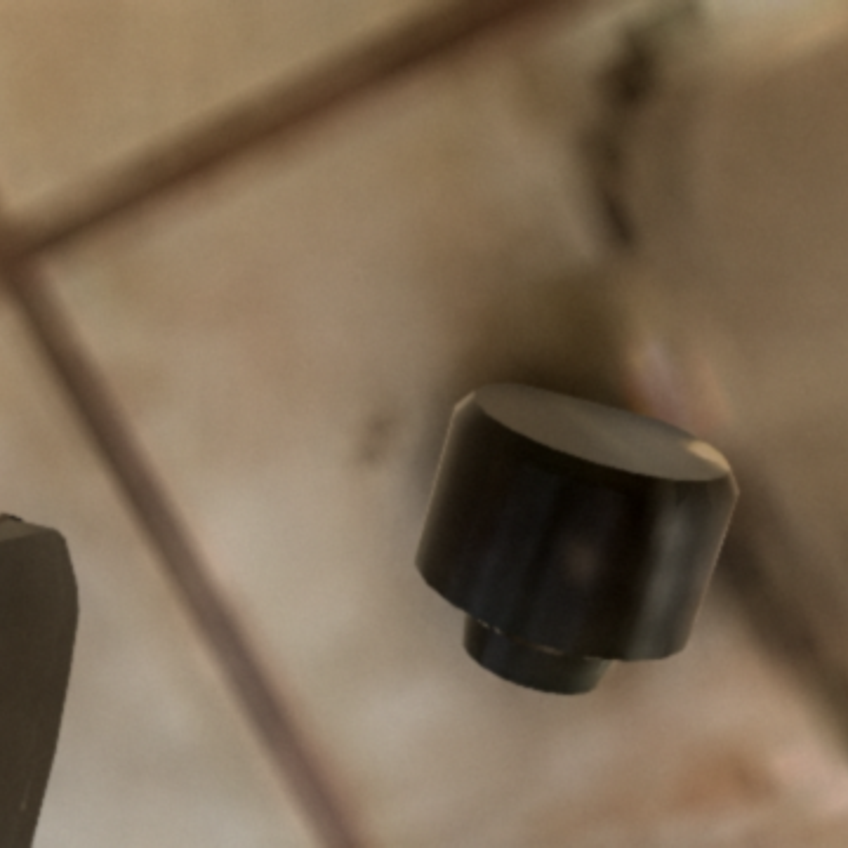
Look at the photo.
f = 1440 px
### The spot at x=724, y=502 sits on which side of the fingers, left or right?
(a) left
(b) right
(b) right

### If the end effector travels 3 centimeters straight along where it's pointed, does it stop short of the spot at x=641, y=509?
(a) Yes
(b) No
(b) No

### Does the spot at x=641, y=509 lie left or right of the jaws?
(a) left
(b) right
(b) right

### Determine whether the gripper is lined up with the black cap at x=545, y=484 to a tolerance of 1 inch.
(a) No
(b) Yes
(b) Yes

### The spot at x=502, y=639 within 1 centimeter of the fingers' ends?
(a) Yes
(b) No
(b) No

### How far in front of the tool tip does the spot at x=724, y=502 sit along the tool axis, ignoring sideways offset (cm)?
1.6 centimeters

